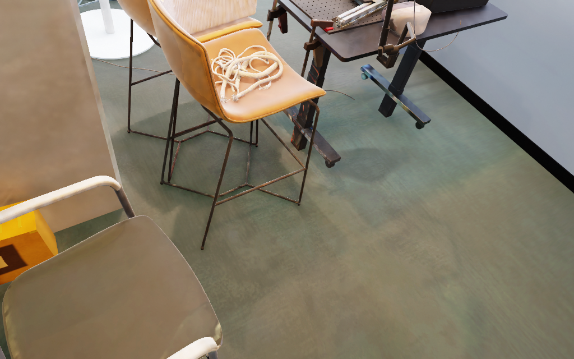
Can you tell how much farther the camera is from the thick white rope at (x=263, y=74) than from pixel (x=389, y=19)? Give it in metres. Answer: Depth difference is 0.27m.
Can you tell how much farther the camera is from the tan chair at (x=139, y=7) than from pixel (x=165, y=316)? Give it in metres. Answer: Depth difference is 0.25m.
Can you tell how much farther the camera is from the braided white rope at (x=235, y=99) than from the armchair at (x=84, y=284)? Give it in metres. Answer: Depth difference is 0.21m.
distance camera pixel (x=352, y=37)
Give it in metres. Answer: About 1.48m.
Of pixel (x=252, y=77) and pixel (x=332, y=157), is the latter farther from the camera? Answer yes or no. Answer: yes
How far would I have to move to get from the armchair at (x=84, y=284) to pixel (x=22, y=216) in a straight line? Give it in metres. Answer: ~0.49m
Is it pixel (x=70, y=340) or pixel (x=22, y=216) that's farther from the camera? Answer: Pixel (x=22, y=216) lies farther out.
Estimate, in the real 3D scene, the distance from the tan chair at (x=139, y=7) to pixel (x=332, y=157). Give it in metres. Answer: ~1.09m
